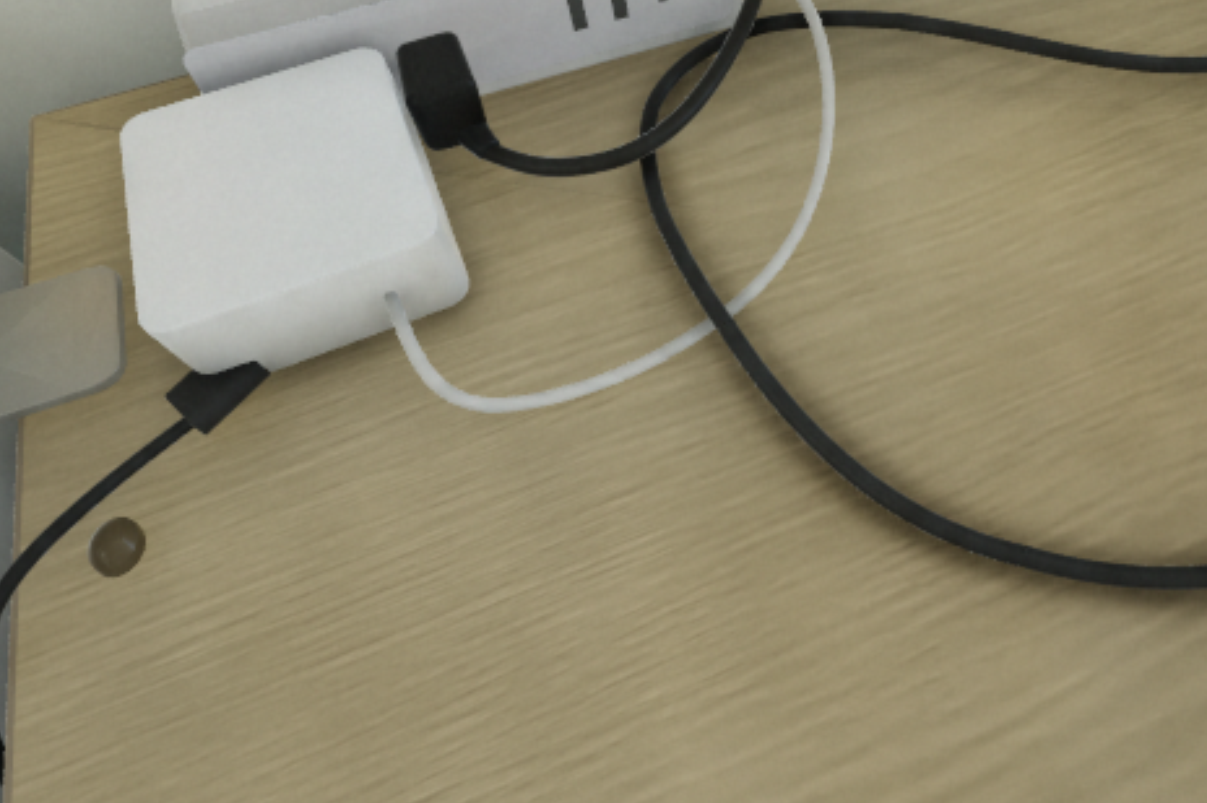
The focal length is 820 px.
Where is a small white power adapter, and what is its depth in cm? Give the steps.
Location: (284, 159)
Edges: (232, 85), (321, 353)
Size in pixels = sqrt((321 - 232)^2 + (353 - 85)^2) = 282 px
Physical size: about 8.9 cm
Distance = focal length * physical size / size in pixels = 820 * 8.9 / 282 = 25.9 cm
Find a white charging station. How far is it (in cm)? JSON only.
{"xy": [451, 11], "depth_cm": 27.1}
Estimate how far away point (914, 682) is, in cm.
19.5
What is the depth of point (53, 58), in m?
0.318
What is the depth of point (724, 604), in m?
0.205
